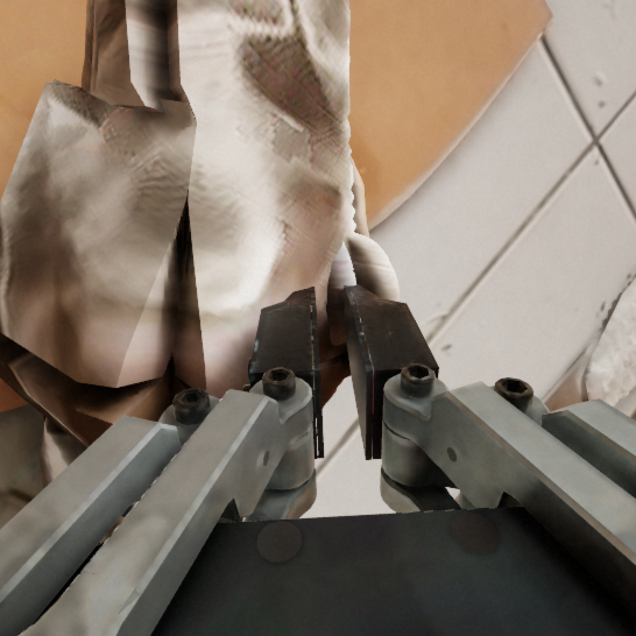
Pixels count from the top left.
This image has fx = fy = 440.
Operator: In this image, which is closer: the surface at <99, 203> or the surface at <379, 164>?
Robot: surface at <99, 203>
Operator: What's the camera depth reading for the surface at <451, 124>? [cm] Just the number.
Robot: 19
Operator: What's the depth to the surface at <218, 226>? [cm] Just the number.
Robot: 10
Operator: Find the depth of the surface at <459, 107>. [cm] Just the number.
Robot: 19
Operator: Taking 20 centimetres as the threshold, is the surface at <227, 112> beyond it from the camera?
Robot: no
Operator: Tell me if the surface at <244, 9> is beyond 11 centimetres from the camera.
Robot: no
